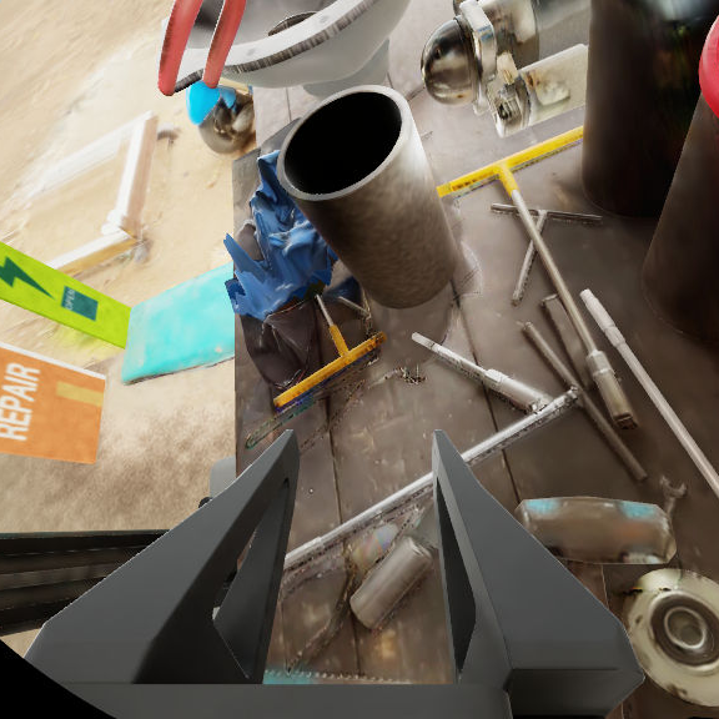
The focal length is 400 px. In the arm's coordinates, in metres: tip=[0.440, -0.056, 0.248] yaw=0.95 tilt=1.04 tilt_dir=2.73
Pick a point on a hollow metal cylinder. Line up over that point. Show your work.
Hollow metal cylinder: pixel (336, 161)
Where the gripper would land: (464, 484)
Error right in the image: about -0.066 m
Error up in the image: about 0.233 m
Image right, in the arm's axes = (cos(yaw), sin(yaw)) = (cos(0.95), sin(0.95)) = (0.582, 0.813)
Image up, in the arm's axes = (-sin(yaw), cos(yaw)) = (-0.813, 0.582)
Move = error right * image right + error up * image up = -0.066 * (0.582, 0.813) + 0.233 * (-0.813, 0.582) = (-0.228, 0.082) m
New position = tip + move = (0.440, -0.056) + (-0.228, 0.082) = (0.212, 0.026) m
Length of the move = sqrt((-0.228)^2 + 0.082^2) = 0.242 m
Lined up before the move (within 0.02 m)? 0.242 >= 0.02, so no
